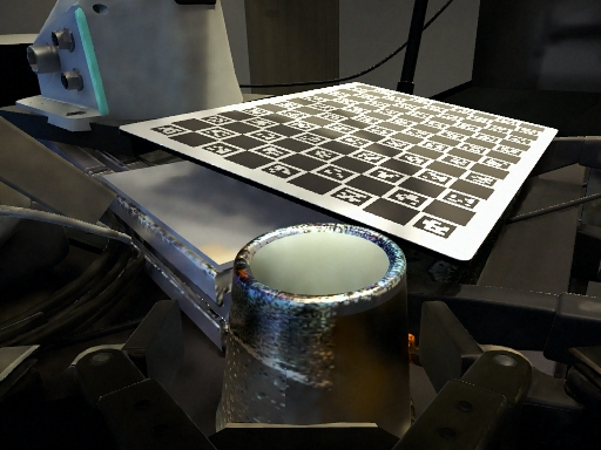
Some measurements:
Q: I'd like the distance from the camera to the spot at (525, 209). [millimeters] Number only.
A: 351
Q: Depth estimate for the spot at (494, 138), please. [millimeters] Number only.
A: 343
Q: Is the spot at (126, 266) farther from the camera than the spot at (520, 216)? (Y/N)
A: N
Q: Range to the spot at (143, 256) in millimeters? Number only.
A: 258
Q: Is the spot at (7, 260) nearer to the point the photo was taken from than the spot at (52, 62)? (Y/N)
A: Y
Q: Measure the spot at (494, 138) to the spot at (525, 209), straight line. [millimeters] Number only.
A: 59
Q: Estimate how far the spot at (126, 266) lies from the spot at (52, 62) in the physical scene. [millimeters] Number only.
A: 231
